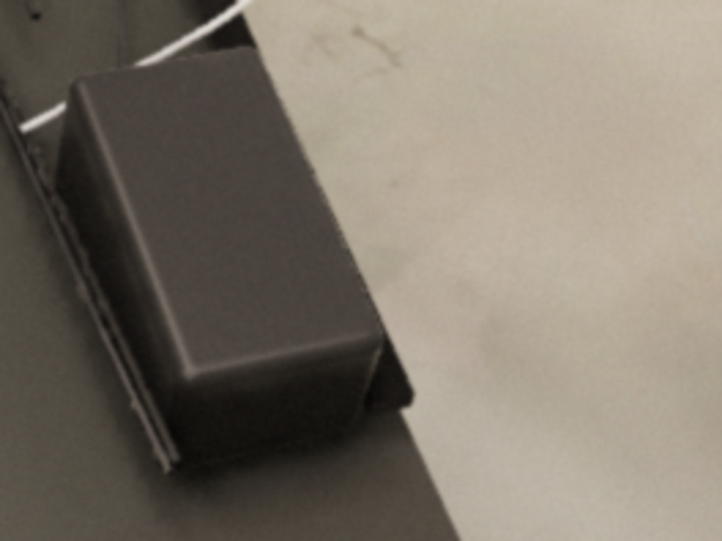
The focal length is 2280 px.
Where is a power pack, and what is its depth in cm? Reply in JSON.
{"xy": [263, 252], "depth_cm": 115.3}
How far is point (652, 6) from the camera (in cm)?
252.0
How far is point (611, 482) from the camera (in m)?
2.08
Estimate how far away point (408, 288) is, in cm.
219.0
